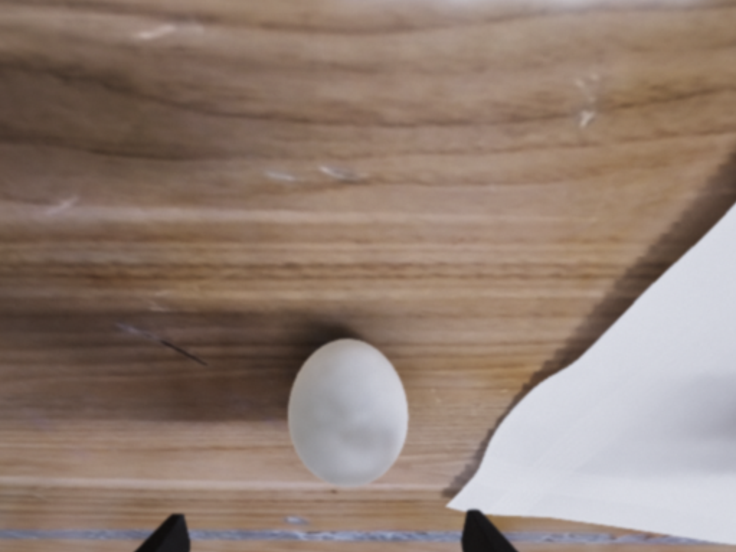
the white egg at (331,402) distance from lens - 4.1 inches
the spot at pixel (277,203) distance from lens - 4.1 inches
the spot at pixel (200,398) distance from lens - 5.9 inches
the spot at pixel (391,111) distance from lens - 3.6 inches
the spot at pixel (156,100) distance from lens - 3.3 inches
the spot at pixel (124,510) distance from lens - 8.3 inches
